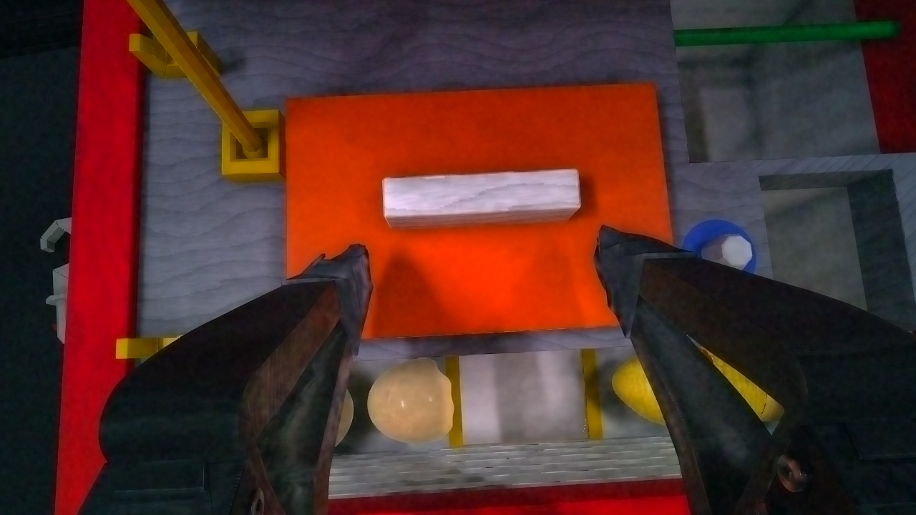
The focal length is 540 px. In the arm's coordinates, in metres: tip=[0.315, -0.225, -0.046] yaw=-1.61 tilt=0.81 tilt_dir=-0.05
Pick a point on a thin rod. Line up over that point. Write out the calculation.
Thin rod: at (252, 144)
Going straight down, the gripper lands at: (477, 254)
Gap right in the picture ≈ -0.071 m
Gap up in the picture ≈ 0.042 m
Picture right, in the arm's axes = (cos(yaw), sin(yaw)) = (cos(-1.61), sin(-1.61)) = (-0.039, -0.999)
Picture up, in the arm's axes = (-sin(yaw), cos(yaw)) = (0.999, -0.039)
Move = gap right × picture right + gap up × picture up = -0.071 × (-0.039, -0.999) + 0.042 × (0.999, -0.039) = (0.045, 0.069) m
Target = tip + move = (0.315, -0.225) + (0.045, 0.069) = (0.360, -0.156) m
Length of the move = √(0.045² + 0.069²) = 0.082 m
Already lined up (within 0.02 m)? 0.082 ≥ 0.02, so no
